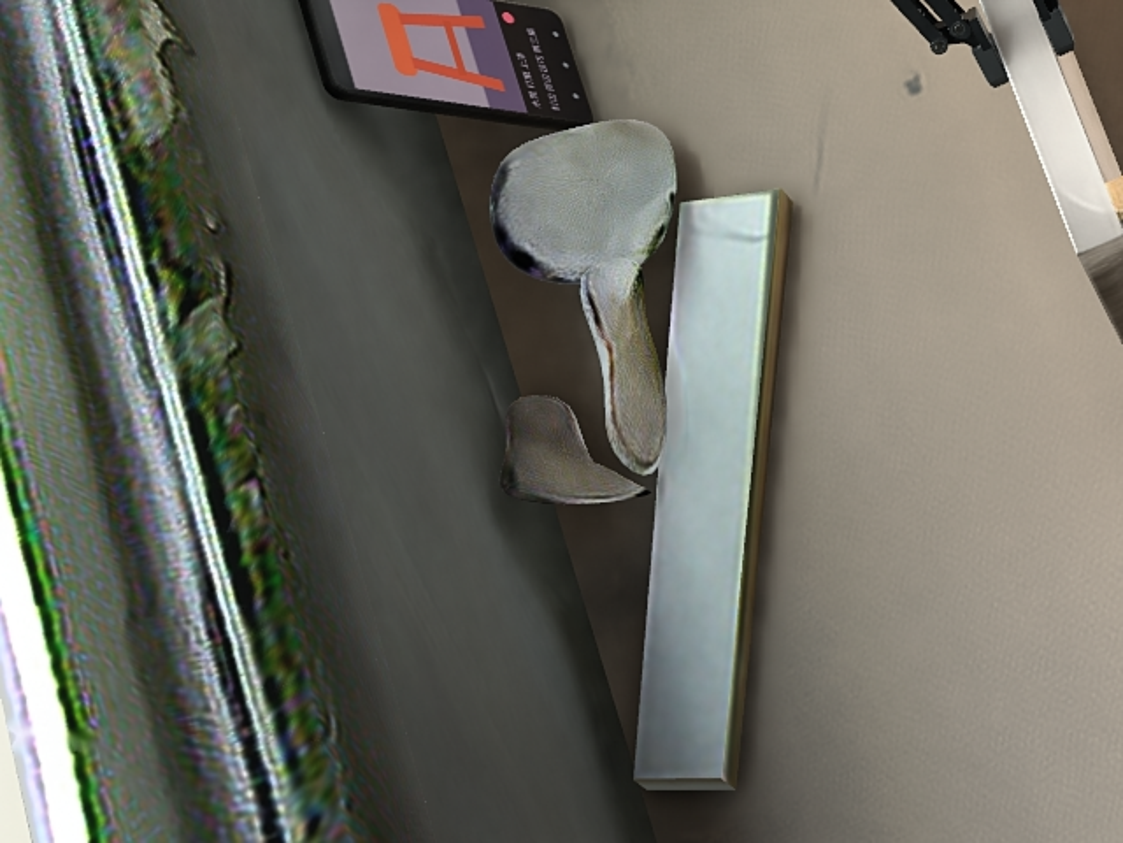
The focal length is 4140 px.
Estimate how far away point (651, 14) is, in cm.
205.4
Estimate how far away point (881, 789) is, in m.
1.859
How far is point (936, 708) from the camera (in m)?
1.862
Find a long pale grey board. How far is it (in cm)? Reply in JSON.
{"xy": [727, 489], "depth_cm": 192.2}
